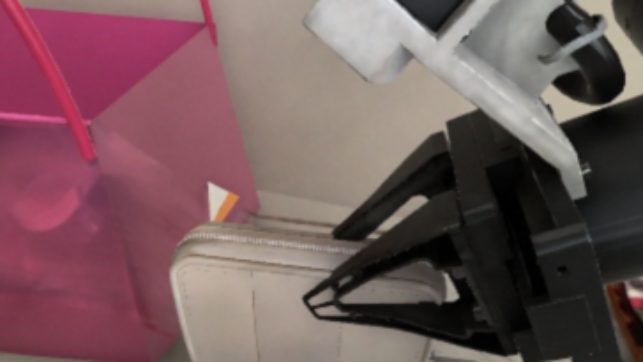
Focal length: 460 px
<question>From where the camera sits, does the spot at pixel (131,267) lie nearer than the beige zip wallet located at (260,279)? True or false?</question>
<answer>false</answer>
<question>From where the camera sits, does the spot at pixel (592,191) lie nearer than the spot at pixel (57,181)? True or false?</question>
<answer>true</answer>
<question>From where the camera sits, does the spot at pixel (113,76) lie nearer than the spot at pixel (458,269)? True or false?</question>
<answer>false</answer>
<question>From where the camera sits, does the spot at pixel (195,221) lie nearer than the spot at pixel (417,324)? True or false?</question>
<answer>false</answer>
<question>Distance, the spot at pixel (57,181) to the beige zip wallet located at (260,279)? Report lengths in mm.</question>
<answer>145 millimetres</answer>
